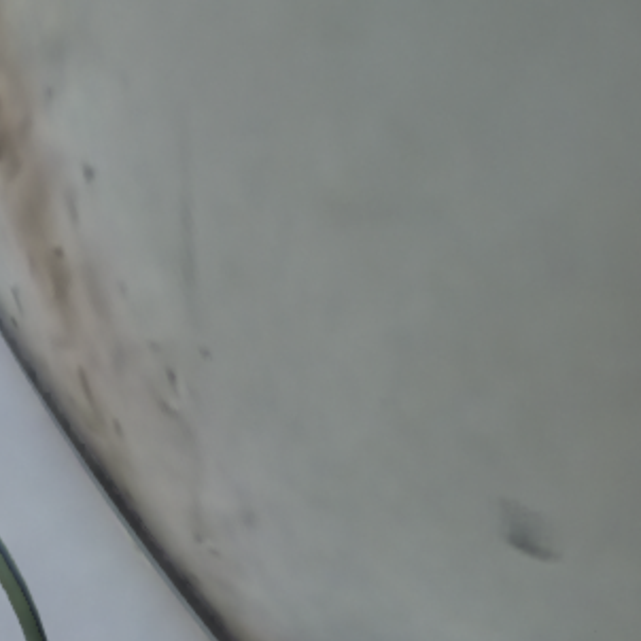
<question>distance camera the spot at (x=15, y=635)
(A) 8.9 cm
(B) 23.3 cm
(C) 14.4 cm
(D) 37.6 cm</question>
<answer>(C) 14.4 cm</answer>
<question>distance from camera to the spot at (x=102, y=605)?
(A) 16.4 cm
(B) 8.0 cm</question>
<answer>(A) 16.4 cm</answer>
<question>Judging from the image, how far is the spot at (x=56, y=527) from the spot at (x=9, y=527)?</question>
<answer>1.6 cm</answer>
<question>How far does the spot at (x=47, y=614) lie from the point of view of this shot?
(A) 10.7 cm
(B) 15.3 cm
(C) 22.0 cm
(D) 7.5 cm</question>
<answer>(B) 15.3 cm</answer>
<question>Distance of the spot at (x=32, y=548) from the lens?
(A) 16.4 cm
(B) 35.9 cm</question>
<answer>(A) 16.4 cm</answer>
<question>I want to know how far the spot at (x=9, y=527) is from the camera.
(A) 16.4 cm
(B) 27.1 cm
(C) 10.0 cm
(D) 6.1 cm</question>
<answer>(A) 16.4 cm</answer>
